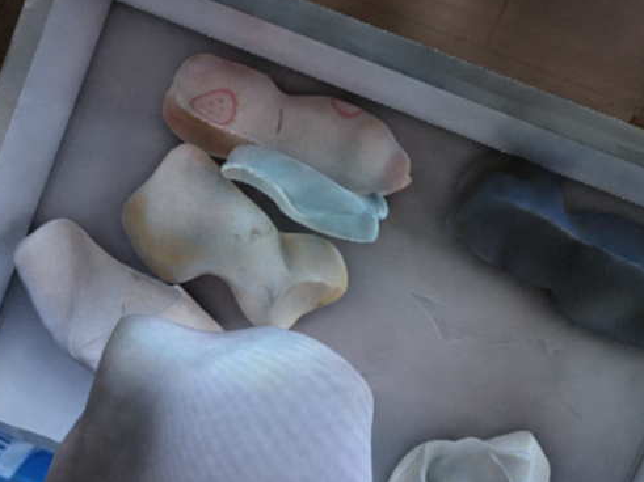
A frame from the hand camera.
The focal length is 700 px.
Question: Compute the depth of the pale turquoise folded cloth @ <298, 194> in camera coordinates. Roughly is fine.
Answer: Around 15 inches

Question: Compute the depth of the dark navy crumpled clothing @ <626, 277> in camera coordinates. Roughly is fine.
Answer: Around 15 inches

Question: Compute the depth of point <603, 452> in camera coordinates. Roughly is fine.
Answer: Around 18 inches

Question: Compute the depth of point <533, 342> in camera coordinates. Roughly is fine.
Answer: Around 18 inches

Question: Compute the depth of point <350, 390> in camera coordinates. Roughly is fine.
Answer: Around 5 inches

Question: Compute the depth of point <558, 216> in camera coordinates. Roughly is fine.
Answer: Around 15 inches

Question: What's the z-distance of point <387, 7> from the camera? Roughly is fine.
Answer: Around 23 inches

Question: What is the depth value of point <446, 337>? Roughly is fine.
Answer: Around 18 inches

